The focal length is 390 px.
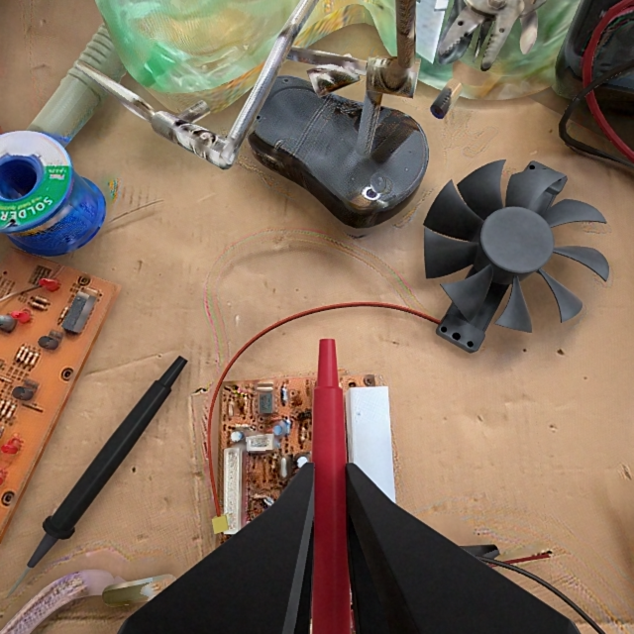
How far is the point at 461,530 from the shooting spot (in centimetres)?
18.1

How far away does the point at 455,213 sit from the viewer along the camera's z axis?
0.652 feet

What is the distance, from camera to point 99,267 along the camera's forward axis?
212 mm

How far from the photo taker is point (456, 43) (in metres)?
0.231

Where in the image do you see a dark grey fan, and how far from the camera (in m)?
[523,229], 0.191 m

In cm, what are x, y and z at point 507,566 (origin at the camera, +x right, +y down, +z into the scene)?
(7.7, 10.0, 15.9)

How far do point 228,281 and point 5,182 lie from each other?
11.9cm

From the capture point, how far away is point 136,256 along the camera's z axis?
213 mm

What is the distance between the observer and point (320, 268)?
8.30 inches

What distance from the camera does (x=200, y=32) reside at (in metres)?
0.212

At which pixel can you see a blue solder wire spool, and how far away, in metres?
(52,187), 0.189 metres

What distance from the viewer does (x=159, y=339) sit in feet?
0.666

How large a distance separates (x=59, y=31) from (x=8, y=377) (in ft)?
0.709

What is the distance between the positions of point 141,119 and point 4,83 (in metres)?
0.089

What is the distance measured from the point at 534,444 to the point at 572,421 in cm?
2.2

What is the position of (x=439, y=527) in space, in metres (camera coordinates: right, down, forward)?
(0.056, 0.097, 0.181)

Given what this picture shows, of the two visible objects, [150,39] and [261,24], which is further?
[261,24]

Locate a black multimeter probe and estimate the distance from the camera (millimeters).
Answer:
(72, 506), 176 millimeters

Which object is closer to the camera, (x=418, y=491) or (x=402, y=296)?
(x=418, y=491)

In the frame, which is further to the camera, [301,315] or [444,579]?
[301,315]
